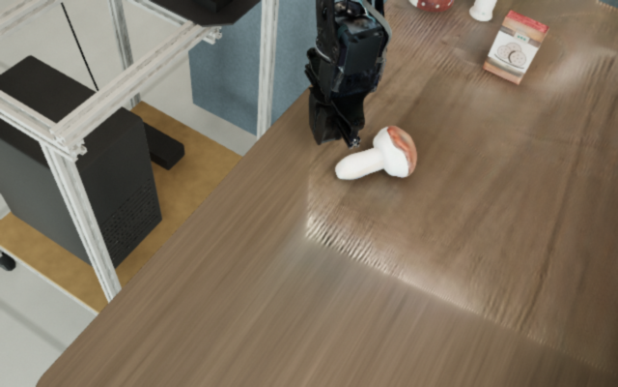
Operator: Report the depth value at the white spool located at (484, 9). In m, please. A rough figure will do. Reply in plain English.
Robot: Along the camera's viewing axis, the white spool located at (484, 9) is 0.72 metres out.
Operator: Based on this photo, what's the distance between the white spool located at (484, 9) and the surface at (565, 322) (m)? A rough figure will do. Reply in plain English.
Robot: Straight-line distance, the white spool located at (484, 9) to the surface at (565, 322): 0.42 metres.
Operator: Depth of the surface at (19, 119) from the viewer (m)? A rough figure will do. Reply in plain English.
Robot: Judging by eye, the surface at (19, 119) is 0.60 metres from the camera.
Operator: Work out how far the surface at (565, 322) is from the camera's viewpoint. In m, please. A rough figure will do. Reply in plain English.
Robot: Relative to the camera, the surface at (565, 322) sits at a depth of 0.49 metres.
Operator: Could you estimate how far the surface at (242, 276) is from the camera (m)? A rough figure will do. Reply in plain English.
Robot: Relative to the camera, the surface at (242, 276) sits at a depth of 0.49 metres.
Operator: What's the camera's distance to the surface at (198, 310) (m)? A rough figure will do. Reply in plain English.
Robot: Judging by eye, the surface at (198, 310) is 0.46 metres from the camera.
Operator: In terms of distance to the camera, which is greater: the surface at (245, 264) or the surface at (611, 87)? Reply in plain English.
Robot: Comparing the surface at (611, 87) and the surface at (245, 264), the more distant object is the surface at (611, 87).
